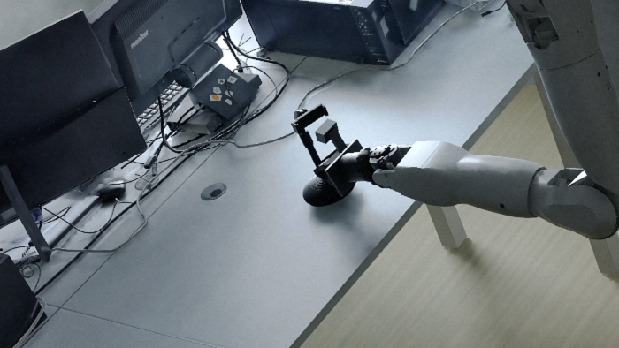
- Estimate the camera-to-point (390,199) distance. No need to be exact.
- It's 3.6m away.
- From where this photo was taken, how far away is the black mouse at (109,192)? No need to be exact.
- 4.0m, roughly.
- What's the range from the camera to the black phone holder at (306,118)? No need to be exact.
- The black phone holder at (306,118) sits about 3.6m away.
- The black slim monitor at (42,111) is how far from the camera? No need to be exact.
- The black slim monitor at (42,111) sits about 3.9m away.
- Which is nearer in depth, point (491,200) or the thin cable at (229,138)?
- Point (491,200), by the look of it.
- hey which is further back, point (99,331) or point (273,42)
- Point (273,42) is further away.
